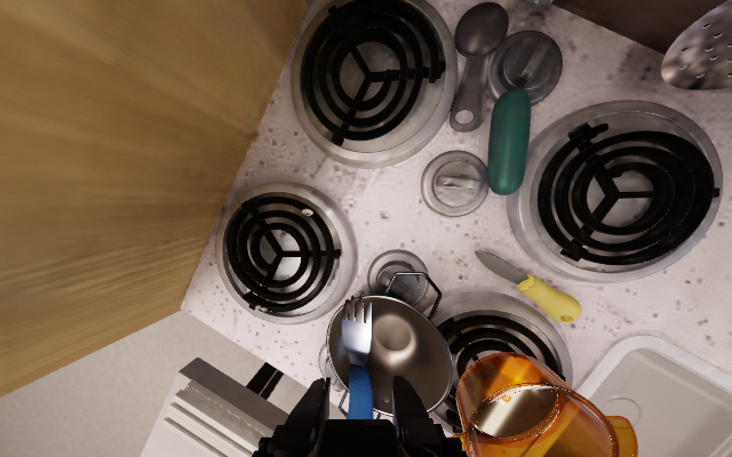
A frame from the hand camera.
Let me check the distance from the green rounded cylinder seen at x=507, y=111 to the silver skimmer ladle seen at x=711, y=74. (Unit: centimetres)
About 8.1 centimetres, straight-line.
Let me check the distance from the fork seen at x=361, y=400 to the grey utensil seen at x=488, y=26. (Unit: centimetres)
About 28.9 centimetres, straight-line.
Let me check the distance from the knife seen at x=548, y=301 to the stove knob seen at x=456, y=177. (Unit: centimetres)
About 11.6 centimetres, straight-line.
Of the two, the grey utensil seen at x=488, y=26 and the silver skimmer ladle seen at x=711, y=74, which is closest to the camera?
Looks like the silver skimmer ladle.
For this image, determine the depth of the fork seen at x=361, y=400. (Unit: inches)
The camera is 6.3 inches from the fork seen at x=361, y=400.
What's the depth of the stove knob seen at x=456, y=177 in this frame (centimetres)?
I'd say 15.6 centimetres.
